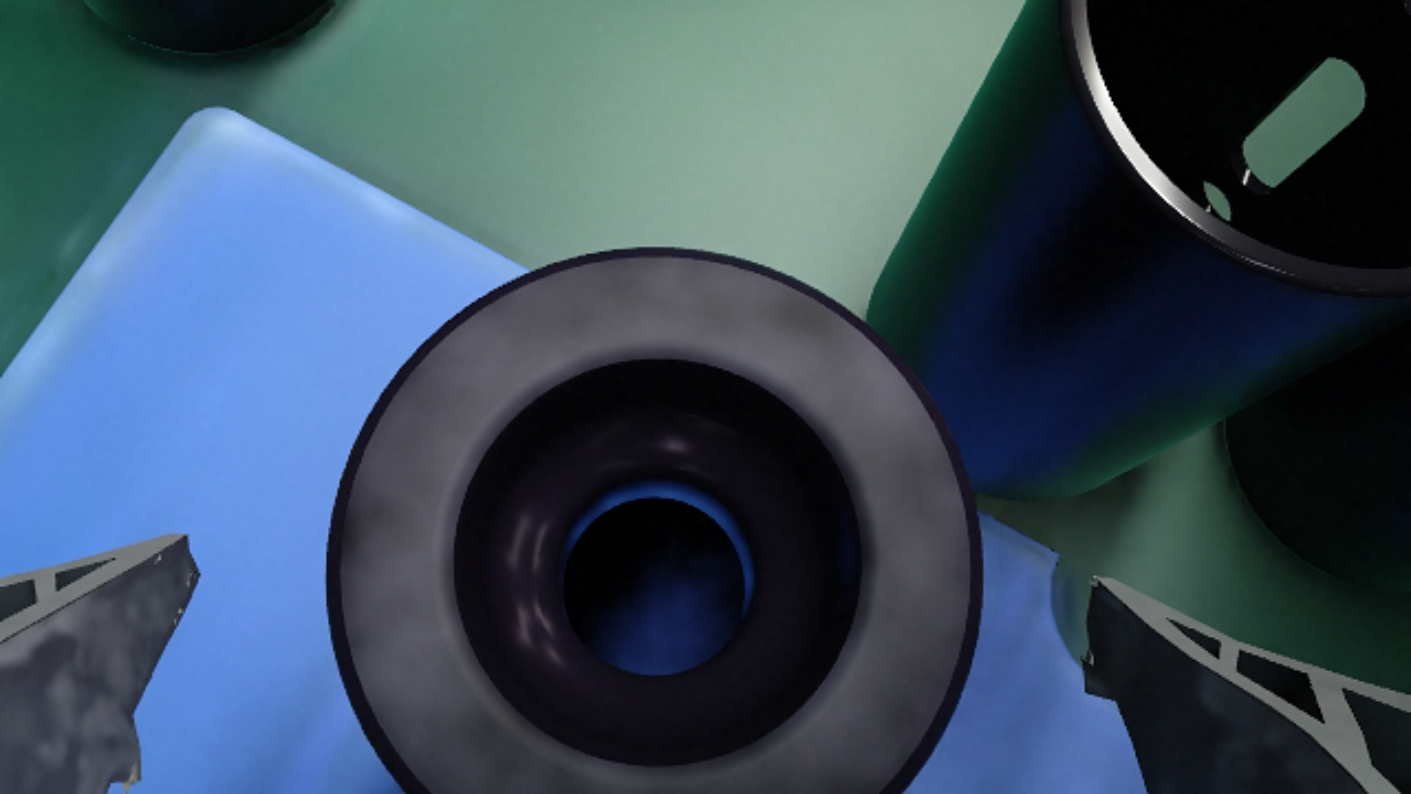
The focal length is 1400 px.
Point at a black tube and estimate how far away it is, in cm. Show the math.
Position in the image: (616, 347)
Edges: (330, 520), (978, 520)
Size in pixels = 978 - 330 = 648 px
True size: about 5.0 cm
Distance = focal length * true size / size in pixels = 1400 * 5.0 / 648 = 10.8 cm
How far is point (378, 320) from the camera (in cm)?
22.8
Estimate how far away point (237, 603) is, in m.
0.22
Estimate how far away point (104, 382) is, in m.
0.22
